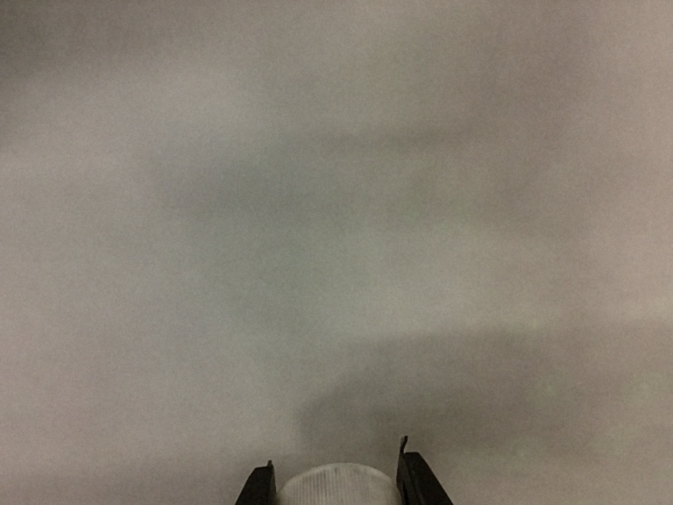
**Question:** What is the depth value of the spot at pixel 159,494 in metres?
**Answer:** 0.114 metres.

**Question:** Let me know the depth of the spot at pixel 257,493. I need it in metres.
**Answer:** 0.076 metres.

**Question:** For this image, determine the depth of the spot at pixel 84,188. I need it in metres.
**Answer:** 0.076 metres.

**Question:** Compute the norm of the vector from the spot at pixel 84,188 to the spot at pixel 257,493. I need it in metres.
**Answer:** 0.075 metres.

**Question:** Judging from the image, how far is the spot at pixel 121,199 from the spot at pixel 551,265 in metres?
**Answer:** 0.101 metres.

